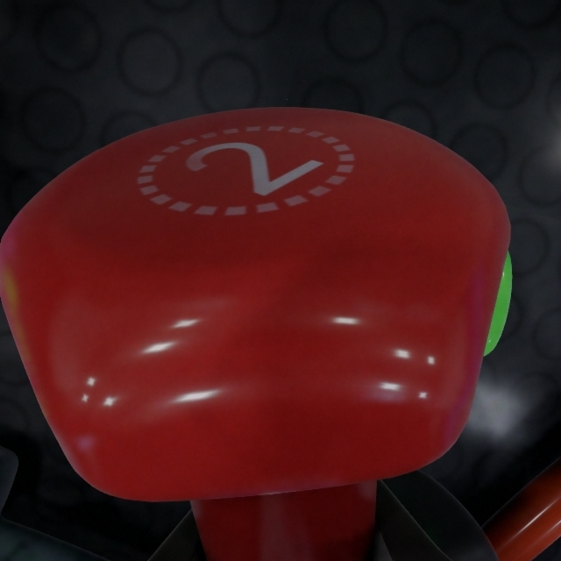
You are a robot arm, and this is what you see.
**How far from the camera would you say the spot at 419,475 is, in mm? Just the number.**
215

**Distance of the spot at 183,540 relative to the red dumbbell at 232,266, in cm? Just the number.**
6.7

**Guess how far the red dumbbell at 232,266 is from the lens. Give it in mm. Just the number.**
35

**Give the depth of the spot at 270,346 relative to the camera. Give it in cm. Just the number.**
3.3

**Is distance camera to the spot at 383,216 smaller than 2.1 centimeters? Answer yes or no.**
no

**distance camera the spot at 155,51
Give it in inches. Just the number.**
8.3

